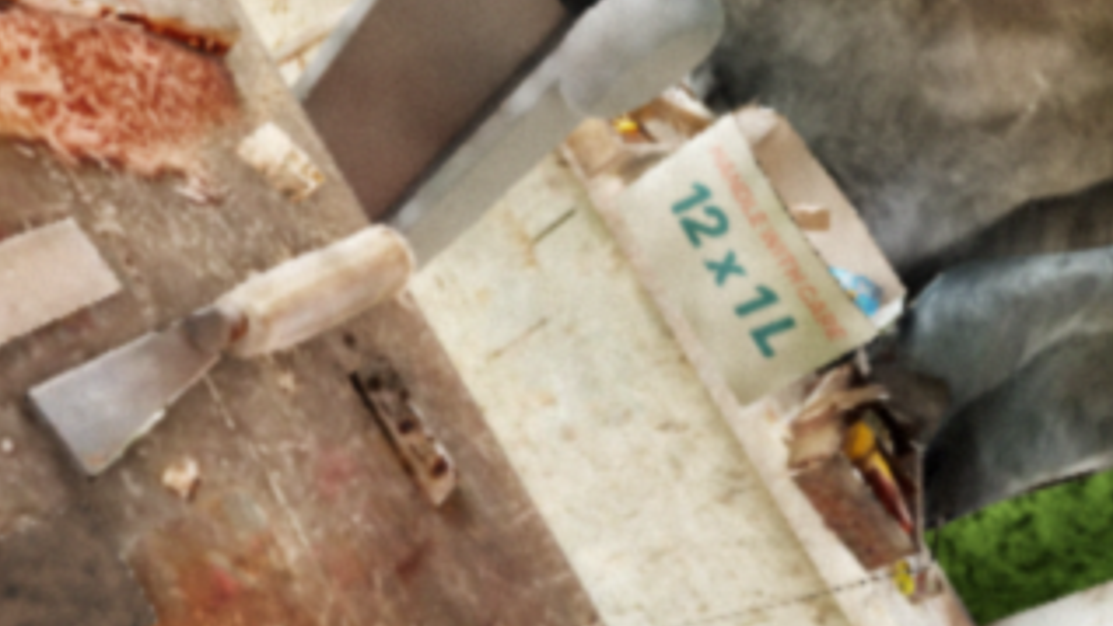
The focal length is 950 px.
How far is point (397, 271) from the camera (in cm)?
51.2
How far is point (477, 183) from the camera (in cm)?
89.5
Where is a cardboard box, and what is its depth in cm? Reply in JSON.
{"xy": [736, 316], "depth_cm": 135.6}
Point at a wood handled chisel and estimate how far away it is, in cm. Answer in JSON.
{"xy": [113, 414], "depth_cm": 36.6}
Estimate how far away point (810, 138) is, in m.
1.594
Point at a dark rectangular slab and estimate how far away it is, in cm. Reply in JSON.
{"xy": [29, 582], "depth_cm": 32.0}
